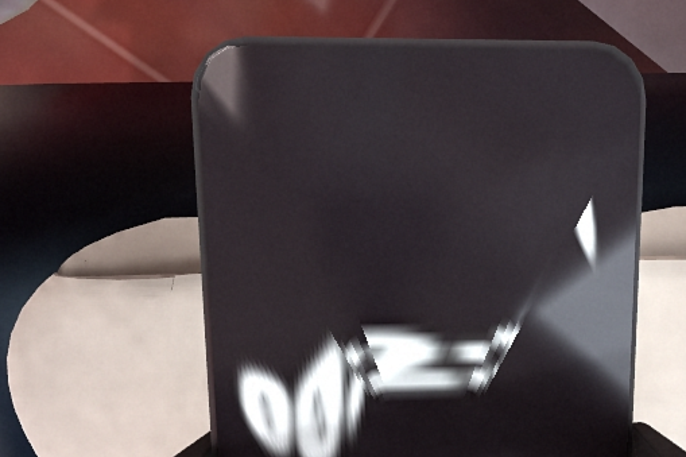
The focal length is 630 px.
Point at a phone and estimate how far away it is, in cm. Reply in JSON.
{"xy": [442, 241], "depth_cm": 10.1}
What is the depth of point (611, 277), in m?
0.104
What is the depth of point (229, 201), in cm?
9.8
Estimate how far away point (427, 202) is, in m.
0.100
